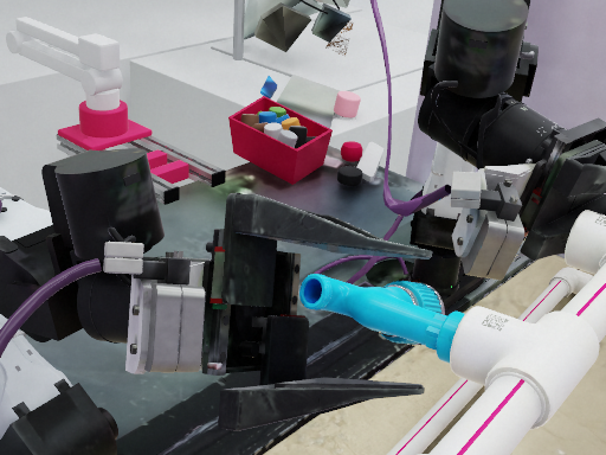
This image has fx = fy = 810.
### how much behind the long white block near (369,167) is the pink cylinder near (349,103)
27.9 cm

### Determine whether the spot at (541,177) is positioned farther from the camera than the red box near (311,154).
no

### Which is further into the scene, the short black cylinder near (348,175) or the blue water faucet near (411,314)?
the short black cylinder

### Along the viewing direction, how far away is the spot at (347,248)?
47.0 cm

